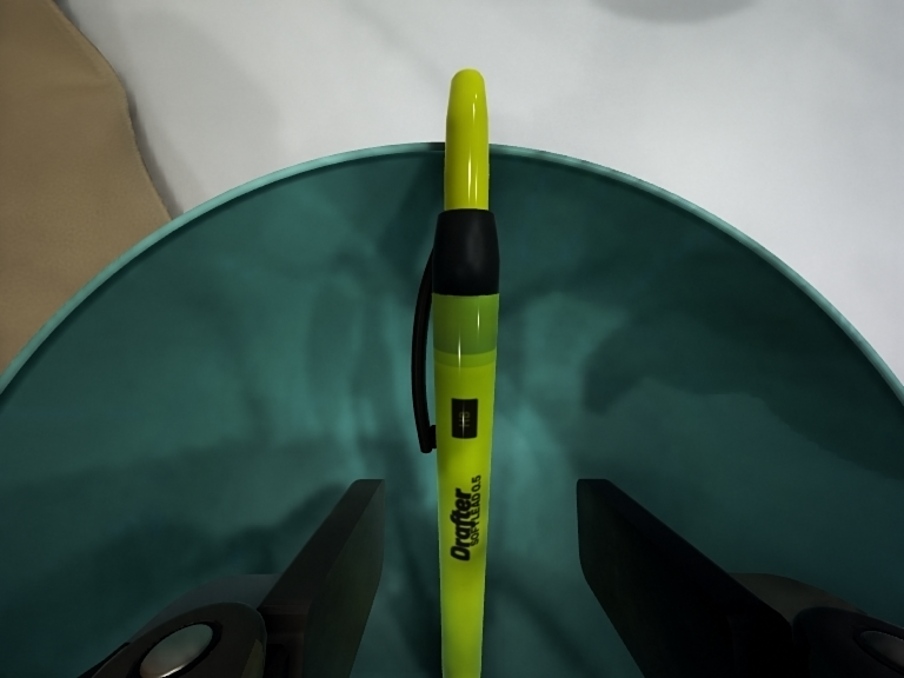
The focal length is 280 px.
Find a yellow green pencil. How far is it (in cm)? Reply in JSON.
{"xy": [454, 267], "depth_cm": 4.7}
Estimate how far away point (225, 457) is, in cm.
8.7
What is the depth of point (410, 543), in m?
0.103
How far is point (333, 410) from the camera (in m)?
0.103
